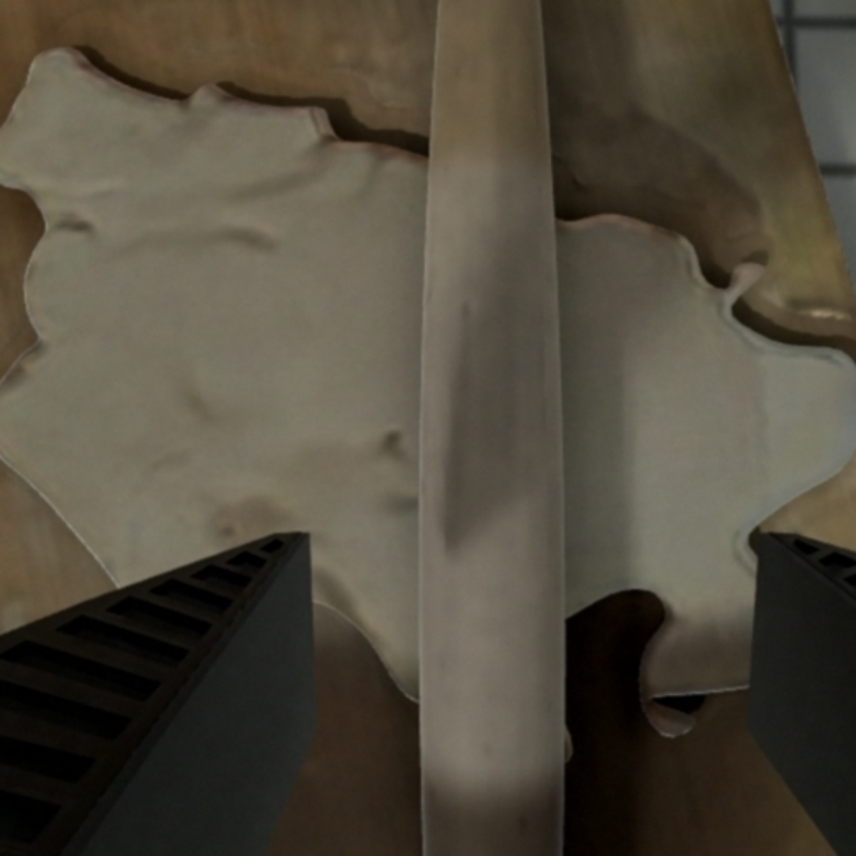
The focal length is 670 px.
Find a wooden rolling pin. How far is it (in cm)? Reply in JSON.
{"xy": [484, 218], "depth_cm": 11.3}
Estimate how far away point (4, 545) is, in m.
0.14
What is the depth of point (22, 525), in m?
0.14
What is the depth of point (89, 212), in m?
0.14
